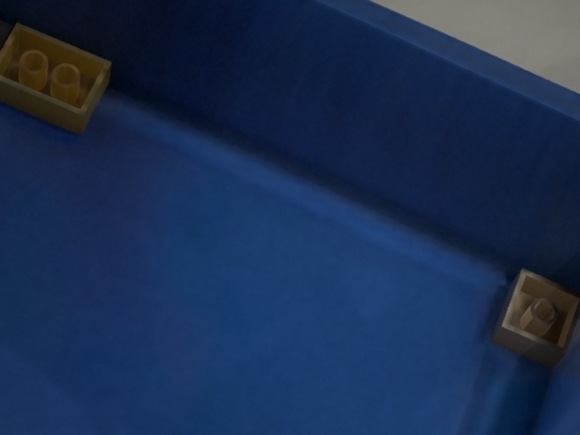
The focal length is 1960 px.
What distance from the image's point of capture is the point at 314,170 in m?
0.455

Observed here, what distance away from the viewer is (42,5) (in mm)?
443

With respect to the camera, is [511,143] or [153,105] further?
[153,105]

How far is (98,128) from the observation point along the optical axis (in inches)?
17.81

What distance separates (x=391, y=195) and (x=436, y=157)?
0.023 metres

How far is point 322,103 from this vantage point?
43.2 cm

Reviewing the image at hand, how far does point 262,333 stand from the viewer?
436mm

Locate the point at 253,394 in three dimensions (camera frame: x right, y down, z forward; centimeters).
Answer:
(-0.8, 3.9, 42.9)

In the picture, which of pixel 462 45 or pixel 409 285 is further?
pixel 409 285

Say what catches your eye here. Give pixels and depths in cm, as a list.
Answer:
- yellow toy brick (49,87): 45.3 cm
- brown toy brick (531,326): 44.0 cm

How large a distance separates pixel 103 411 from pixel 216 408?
0.97 inches

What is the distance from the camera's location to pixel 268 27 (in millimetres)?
418

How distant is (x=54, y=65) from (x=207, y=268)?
61 millimetres

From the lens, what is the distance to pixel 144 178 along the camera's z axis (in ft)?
1.471

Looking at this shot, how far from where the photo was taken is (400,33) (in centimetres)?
40.4

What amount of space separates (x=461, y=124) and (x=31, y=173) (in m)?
0.099

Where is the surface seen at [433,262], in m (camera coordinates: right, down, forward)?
(0.033, 0.010, 0.451)
